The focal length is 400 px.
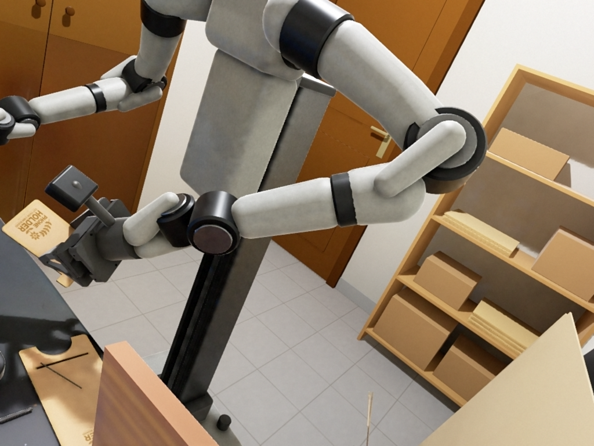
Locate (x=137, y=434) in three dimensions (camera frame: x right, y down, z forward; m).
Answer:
(-0.145, 0.192, 0.364)

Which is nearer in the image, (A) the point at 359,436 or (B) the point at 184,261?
(A) the point at 359,436

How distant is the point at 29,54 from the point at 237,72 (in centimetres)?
121.9

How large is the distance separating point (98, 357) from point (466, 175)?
1.837ft

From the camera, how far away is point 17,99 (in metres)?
0.80

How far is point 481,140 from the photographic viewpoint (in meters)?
0.43

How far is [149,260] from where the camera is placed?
2.17m

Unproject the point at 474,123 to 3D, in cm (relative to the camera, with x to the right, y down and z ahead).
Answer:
(19.4, -10.9, 44.0)

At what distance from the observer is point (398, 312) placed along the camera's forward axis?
2.13 meters

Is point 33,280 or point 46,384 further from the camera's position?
point 33,280

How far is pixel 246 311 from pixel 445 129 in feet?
6.00

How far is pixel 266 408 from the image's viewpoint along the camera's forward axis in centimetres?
161.0

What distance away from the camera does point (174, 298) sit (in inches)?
77.86

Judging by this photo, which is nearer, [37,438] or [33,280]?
[37,438]

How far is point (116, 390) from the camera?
1.221 feet

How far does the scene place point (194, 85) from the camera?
7.073 feet

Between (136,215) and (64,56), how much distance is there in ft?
4.71
